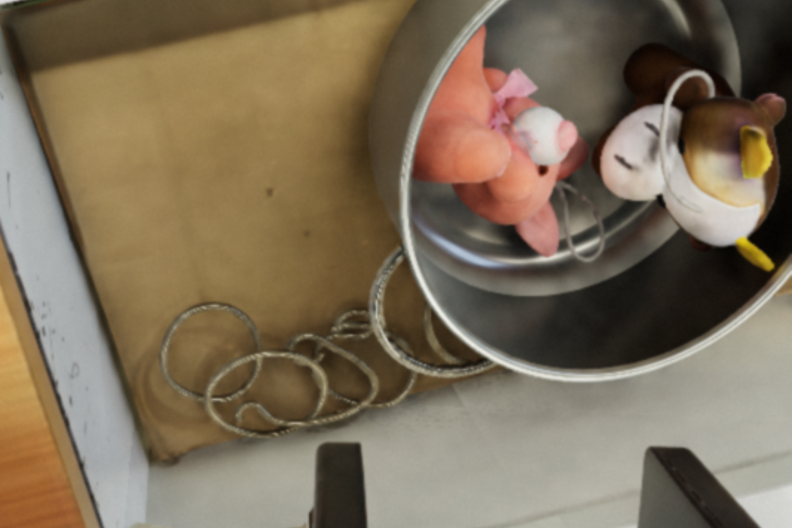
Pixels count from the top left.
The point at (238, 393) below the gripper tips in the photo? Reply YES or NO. NO.
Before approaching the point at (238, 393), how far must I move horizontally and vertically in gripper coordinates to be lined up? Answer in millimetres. Left: 58 millimetres and down: 36 millimetres.
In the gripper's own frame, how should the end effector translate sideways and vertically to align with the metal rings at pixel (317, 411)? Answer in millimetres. Left: 33 millimetres and down: 44 millimetres.
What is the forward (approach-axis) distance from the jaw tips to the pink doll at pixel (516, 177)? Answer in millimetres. 99 millimetres.
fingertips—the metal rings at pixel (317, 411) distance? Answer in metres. 0.157 metres.
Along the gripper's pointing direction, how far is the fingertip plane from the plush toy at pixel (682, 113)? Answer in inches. 4.5 inches.
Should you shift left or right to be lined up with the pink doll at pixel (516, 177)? Right.
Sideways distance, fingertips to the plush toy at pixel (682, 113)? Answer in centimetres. Right: 6.7 centimetres.
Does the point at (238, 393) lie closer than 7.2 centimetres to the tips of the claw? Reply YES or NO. NO.
